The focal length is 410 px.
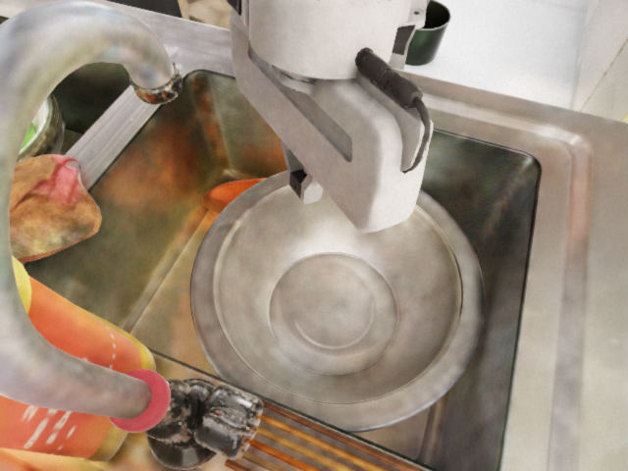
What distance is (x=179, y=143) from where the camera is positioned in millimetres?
508

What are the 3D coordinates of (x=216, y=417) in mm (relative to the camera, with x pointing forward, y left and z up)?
(209, 49, -92)

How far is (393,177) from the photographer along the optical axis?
0.734 feet

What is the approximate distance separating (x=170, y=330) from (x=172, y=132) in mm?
238

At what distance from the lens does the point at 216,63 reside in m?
0.50

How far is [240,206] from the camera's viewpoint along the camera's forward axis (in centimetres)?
48.1

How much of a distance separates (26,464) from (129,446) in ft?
0.30

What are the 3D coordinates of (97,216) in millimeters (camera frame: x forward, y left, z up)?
(375, 196, 17)

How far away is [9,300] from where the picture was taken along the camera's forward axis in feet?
0.35

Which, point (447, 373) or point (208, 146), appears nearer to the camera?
point (447, 373)

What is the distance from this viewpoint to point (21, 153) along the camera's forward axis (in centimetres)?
51.8

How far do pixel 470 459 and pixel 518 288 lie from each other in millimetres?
142

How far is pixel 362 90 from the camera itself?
22.8 centimetres

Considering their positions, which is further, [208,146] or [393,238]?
[208,146]

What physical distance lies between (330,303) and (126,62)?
16.13 inches

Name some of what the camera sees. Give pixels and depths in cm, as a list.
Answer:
- dark tap handle [227,427]: 20.9 cm
- wooden chopsticks [284,412]: 28.4 cm

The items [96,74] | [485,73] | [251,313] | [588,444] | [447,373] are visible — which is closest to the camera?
[588,444]

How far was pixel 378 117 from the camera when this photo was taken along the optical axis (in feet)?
0.69
